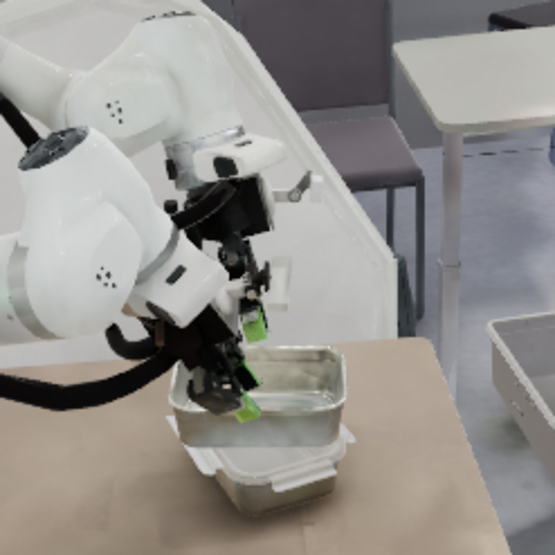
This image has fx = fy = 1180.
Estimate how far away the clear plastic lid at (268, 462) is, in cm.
121.3
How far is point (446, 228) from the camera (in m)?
2.663
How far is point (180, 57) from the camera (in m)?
1.196
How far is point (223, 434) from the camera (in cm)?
122.8
